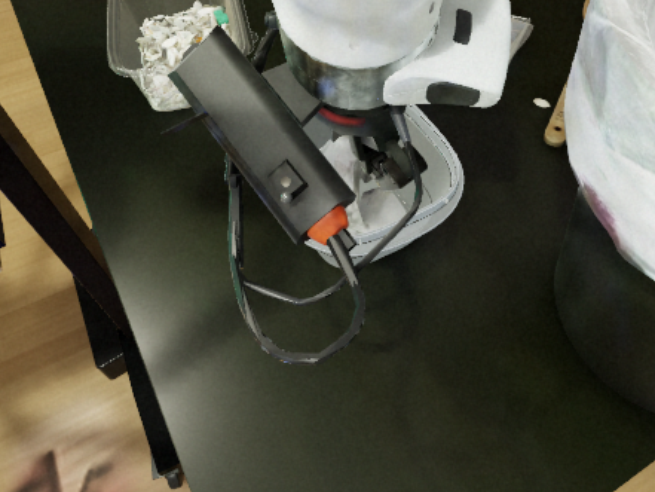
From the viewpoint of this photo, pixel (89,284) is 961 millimeters away.
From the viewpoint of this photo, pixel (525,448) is 402 millimeters away.
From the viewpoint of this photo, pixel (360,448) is 411 millimeters away.
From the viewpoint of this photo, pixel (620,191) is 247 millimeters away.
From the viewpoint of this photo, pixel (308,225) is 307 millimeters away.
